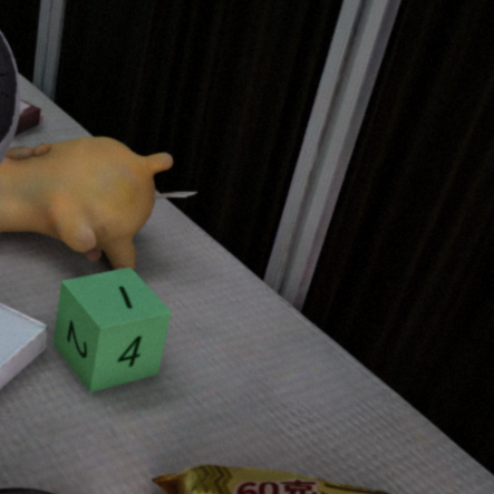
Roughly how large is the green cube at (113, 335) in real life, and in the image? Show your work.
Real size: about 9.2 cm
Opposite edges: (101, 273), (123, 383)
Apparent size = sqrt((123 - 101)^2 + (383 - 273)^2) = 112 px
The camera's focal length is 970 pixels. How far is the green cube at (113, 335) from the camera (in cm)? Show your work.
Distance from the camera = focal length * real size / apparent size = 970 * 9.2 / 112 = 79.7 cm
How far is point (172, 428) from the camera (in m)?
0.761
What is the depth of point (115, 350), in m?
0.764
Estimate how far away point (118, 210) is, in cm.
88.4
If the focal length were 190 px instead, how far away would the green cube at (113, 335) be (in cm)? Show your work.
Distance from the camera = focal length * real size / apparent size = 190 * 9.2 / 112 = 15.6 cm
